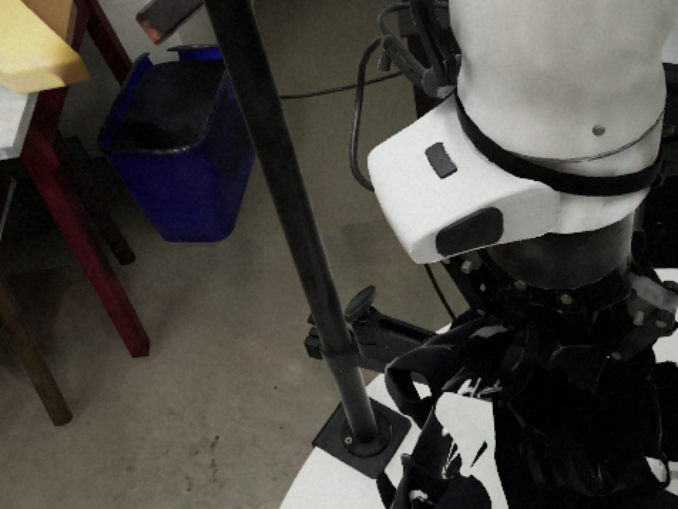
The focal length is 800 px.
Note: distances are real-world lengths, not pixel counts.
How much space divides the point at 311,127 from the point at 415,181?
6.394 ft

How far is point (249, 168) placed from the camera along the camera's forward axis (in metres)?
2.19

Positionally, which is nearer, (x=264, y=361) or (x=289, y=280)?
(x=264, y=361)

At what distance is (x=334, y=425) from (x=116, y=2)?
1405 mm

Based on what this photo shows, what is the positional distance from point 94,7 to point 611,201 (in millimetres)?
1726

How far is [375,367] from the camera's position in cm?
74.9

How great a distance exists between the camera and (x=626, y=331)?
44.3cm

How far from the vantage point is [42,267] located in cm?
211.5

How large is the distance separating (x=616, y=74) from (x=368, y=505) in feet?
2.16

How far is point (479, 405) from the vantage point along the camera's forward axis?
903 millimetres

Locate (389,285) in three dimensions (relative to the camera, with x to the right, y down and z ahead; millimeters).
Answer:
(119, 70, 1889)

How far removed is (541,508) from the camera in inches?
22.96

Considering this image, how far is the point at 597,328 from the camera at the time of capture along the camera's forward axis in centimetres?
46.5

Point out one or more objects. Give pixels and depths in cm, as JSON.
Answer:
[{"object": "black stand", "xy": [234, 19], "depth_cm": 46.2}, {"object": "black garment", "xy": [591, 419], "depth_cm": 59.0}]

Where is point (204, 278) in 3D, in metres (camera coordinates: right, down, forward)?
(-0.333, 0.057, 1.997)

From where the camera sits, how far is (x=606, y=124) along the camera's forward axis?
31.0cm
